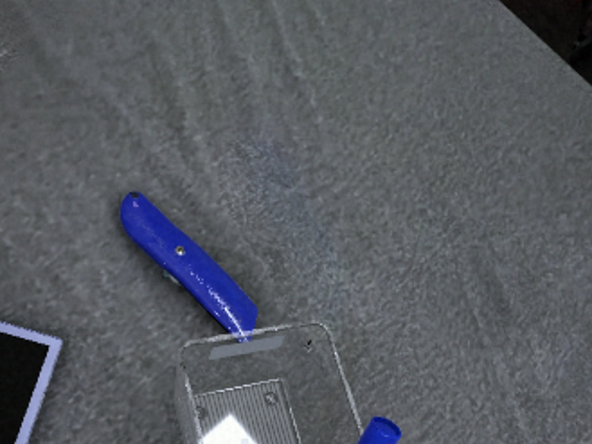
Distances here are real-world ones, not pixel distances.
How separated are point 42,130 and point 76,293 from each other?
0.450 feet

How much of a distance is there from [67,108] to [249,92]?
0.492 ft

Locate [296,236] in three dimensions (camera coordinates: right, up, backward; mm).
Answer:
(0, -11, -672)

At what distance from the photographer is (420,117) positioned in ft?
2.523

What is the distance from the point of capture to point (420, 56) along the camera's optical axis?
0.806 meters

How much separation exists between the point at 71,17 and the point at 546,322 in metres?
0.458

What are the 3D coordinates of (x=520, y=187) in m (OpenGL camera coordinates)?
(0.195, 0.030, -0.763)

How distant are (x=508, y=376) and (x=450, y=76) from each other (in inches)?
11.34

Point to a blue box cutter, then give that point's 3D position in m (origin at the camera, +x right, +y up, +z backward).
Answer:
(175, 250), at (-0.086, -0.021, -0.618)

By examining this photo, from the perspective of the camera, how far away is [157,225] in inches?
24.59

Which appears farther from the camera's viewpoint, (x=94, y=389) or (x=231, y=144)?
(x=231, y=144)

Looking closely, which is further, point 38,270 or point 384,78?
point 384,78

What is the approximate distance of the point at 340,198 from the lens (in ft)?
2.309

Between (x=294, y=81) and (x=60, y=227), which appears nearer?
(x=60, y=227)

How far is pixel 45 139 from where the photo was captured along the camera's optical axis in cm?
65.0

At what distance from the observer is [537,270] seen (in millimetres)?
723

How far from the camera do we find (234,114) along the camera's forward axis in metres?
0.713

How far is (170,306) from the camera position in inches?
24.13
